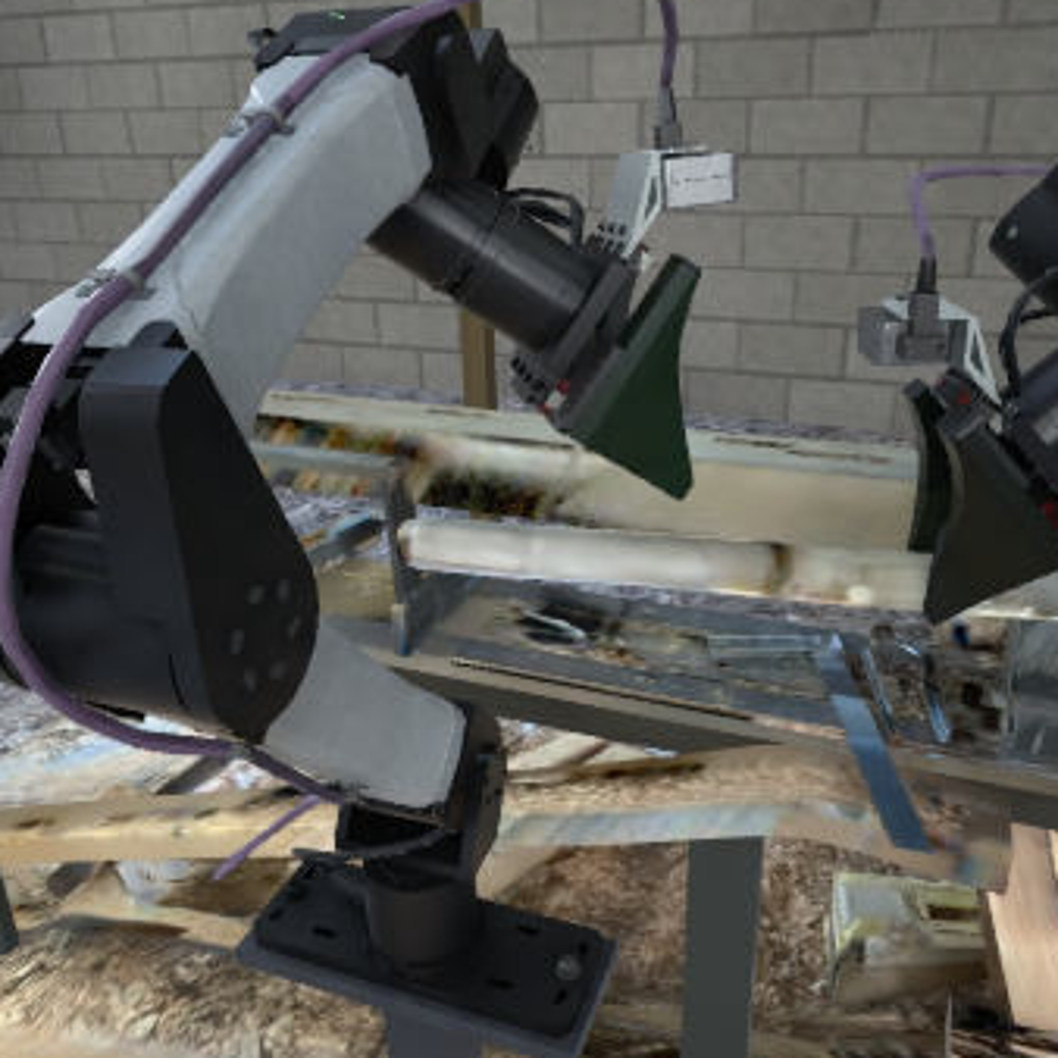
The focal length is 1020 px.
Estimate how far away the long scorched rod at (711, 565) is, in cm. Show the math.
Physical size ≈ 29.5 cm
Edge pixels: (398, 539), (926, 583)
Apparent size = √((926 − 398)² + (583 − 539)²) = 530 px
Distance from the camera = focal length × physical size ÷ apparent size = 1020 × 29.5 ÷ 530 = 56.8 cm
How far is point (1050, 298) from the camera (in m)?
0.545
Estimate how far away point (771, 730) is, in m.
0.804
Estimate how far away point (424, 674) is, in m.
0.953
